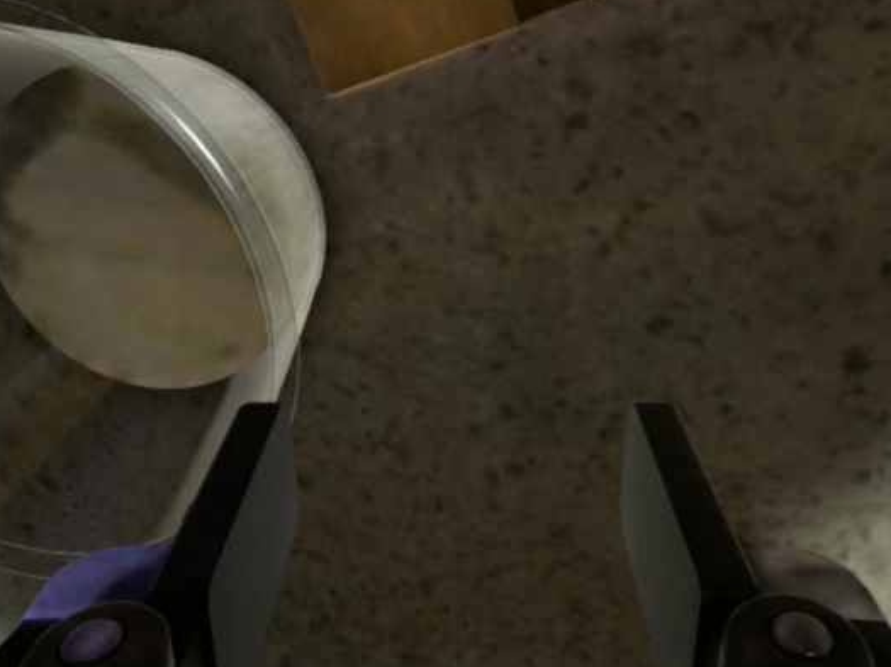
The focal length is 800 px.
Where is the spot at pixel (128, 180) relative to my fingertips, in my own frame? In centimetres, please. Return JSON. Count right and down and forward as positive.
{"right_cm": -9.0, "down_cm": -1.0, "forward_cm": 10.5}

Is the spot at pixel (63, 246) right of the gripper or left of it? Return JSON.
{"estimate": "left"}

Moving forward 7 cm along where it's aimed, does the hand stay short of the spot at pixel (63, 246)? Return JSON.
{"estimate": true}

